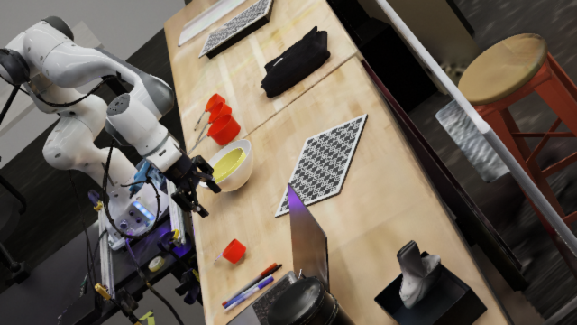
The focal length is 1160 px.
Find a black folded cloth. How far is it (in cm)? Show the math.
Location: (278, 73)
Endpoints: (263, 88), (327, 39)
Size in pixels = sqrt((327 - 263)^2 + (88 - 39)^2) = 81 px
True size ≈ 24.0 cm
Depth = focal length * true size / size in pixels = 1160 * 24.0 / 81 = 343.7 cm
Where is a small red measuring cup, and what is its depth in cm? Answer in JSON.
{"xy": [233, 256], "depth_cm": 275.0}
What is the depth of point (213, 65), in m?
3.953
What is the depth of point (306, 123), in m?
3.125
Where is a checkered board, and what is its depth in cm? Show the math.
Location: (238, 28)
Endpoints: (199, 54), (273, 5)
Size in pixels = sqrt((273 - 199)^2 + (54 - 5)^2) = 89 px
True size ≈ 30.6 cm
Depth = focal length * true size / size in pixels = 1160 * 30.6 / 89 = 398.8 cm
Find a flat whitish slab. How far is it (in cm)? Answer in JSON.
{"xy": [224, 6], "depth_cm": 433.8}
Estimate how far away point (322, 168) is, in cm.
284.9
